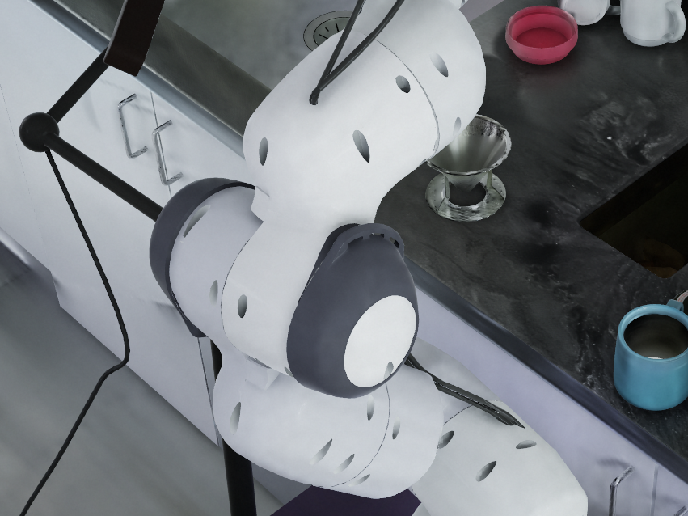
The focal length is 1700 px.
Operator: Report the depth value at the metal coffee dripper @ x=492, y=137. A rough figure will do.
Robot: The camera is 2.0 metres from the metal coffee dripper @ x=492, y=137.
Operator: How long would a straight line from the red lid @ x=533, y=35 to the metal coffee dripper @ x=492, y=137 be? A rough figure will do.
Robot: About 0.3 metres, straight-line.
Operator: Tell me how far into the scene the blue mug @ x=659, y=336 sits, measured from the camera. A rough figure will do.
Robot: That's 1.8 metres.
Operator: distance camera the spot at pixel x=513, y=68
A rough figure will do.
Robot: Approximately 2.2 metres.
Operator: What is the Euclidean distance between the blue mug @ x=659, y=336 and the spot at pixel x=564, y=183? A rough figure will do.
Robot: Estimated: 0.3 metres.
